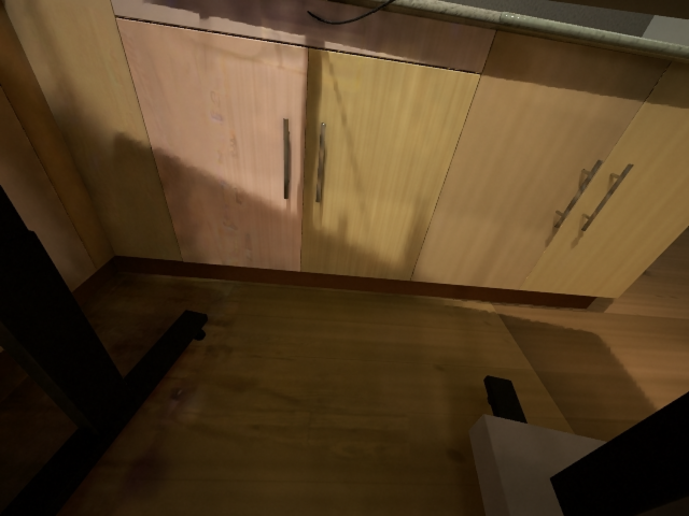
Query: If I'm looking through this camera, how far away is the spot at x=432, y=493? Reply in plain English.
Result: 590 millimetres.
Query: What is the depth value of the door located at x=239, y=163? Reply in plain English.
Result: Estimated at 737 millimetres.
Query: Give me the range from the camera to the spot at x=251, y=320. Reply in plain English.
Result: The camera is 912 millimetres from the spot at x=251, y=320.
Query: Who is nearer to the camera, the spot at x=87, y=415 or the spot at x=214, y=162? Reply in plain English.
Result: That's the spot at x=87, y=415.
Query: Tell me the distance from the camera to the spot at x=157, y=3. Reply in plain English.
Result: I'd estimate 549 millimetres.
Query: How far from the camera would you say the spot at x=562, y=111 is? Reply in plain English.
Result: 676 millimetres, roughly.
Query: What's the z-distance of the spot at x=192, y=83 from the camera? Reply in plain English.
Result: 628 millimetres or so.
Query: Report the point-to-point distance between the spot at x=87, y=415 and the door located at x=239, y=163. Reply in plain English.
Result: About 624 millimetres.
